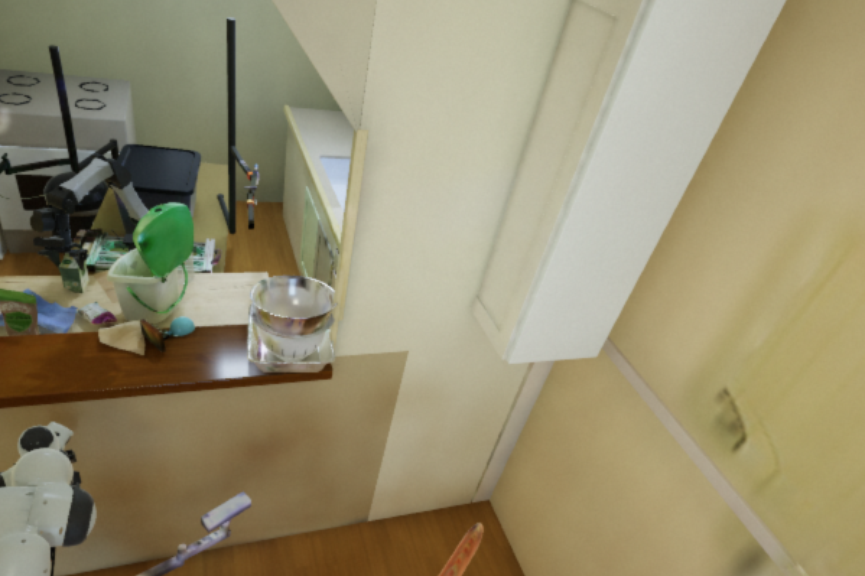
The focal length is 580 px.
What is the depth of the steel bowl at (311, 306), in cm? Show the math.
Real span: about 25.4 cm
Edge pixels: (254, 306), (336, 306)
Apparent span = 336 - 254 = 82 px
Distance = focal length * real span / apparent span = 580 * 25.4 / 82 = 179.7 cm
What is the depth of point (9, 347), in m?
1.69
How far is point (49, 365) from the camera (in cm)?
166.6
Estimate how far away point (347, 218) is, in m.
1.59
